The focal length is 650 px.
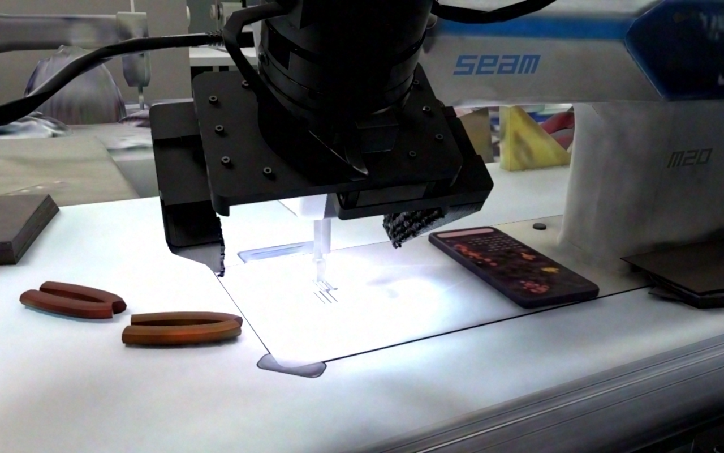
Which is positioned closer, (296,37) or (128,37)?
(296,37)

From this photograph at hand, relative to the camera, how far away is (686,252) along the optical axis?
0.568 metres

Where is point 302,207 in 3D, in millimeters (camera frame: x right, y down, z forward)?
(-42, -13, 451)

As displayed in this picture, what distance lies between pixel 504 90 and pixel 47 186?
1.922 feet

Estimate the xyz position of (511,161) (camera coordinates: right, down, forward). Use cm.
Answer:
(20.8, -9.1, 90.1)

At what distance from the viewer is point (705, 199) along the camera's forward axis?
584 millimetres

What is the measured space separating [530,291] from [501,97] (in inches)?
5.96

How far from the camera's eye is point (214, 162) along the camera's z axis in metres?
0.244

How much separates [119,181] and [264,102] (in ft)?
2.343

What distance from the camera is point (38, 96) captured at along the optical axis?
0.227 meters

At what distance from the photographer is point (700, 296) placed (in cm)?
48.9

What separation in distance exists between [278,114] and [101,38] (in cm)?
128.8

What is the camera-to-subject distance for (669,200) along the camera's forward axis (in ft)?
1.856

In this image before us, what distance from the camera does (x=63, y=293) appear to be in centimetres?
48.3

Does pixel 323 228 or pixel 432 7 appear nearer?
pixel 432 7

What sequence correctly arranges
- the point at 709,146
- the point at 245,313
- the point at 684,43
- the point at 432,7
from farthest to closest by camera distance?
the point at 709,146
the point at 684,43
the point at 245,313
the point at 432,7

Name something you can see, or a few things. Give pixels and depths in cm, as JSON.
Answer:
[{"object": "dark brown sheet", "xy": [702, 266], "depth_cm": 53.9}, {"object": "black phone", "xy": [512, 259], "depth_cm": 56.6}, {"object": "yellow triangular block", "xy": [520, 146], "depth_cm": 90.2}]

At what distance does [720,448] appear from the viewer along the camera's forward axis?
304mm
